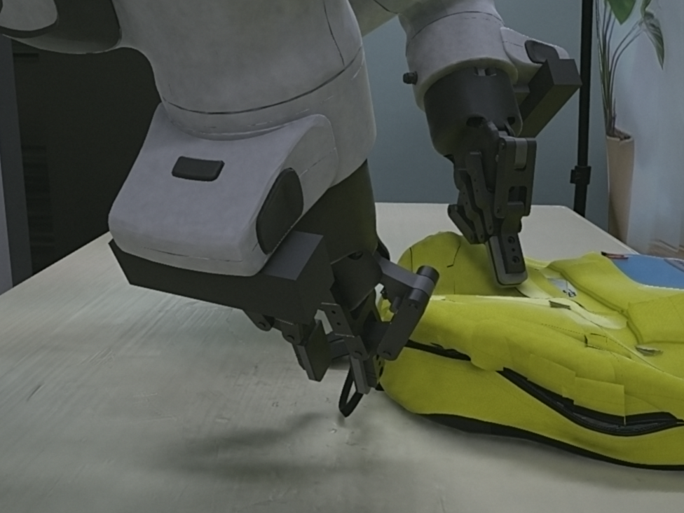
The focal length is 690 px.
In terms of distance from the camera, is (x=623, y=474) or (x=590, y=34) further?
(x=590, y=34)

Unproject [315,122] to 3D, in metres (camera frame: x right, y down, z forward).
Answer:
(-0.010, -0.051, 0.263)

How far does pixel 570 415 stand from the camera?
1.260 ft

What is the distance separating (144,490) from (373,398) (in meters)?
0.166

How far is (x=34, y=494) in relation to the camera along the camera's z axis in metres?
0.353

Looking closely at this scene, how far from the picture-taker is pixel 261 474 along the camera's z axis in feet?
1.231

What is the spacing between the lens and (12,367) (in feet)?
1.654

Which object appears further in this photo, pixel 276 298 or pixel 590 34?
pixel 590 34

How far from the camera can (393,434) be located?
0.420 metres

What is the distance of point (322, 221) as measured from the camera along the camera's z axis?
1.006 ft

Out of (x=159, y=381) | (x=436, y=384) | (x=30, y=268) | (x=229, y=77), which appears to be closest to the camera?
(x=229, y=77)

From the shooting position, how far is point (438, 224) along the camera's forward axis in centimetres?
103.0

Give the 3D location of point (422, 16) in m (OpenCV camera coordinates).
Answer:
(0.068, -0.201, 0.577)

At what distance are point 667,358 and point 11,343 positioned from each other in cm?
47.5

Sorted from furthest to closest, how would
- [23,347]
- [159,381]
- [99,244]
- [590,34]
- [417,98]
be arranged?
[590,34] > [99,244] > [417,98] > [23,347] > [159,381]

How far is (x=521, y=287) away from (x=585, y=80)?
88.1 cm

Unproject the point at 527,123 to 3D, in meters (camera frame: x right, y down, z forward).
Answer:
(0.162, -0.117, 0.608)

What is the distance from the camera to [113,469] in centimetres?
37.7

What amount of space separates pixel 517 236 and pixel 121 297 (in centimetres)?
37.8

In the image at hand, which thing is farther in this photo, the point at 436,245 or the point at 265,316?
the point at 436,245

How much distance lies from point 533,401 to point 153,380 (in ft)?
0.847

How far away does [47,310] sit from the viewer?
0.628 meters

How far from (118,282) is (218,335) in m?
0.195
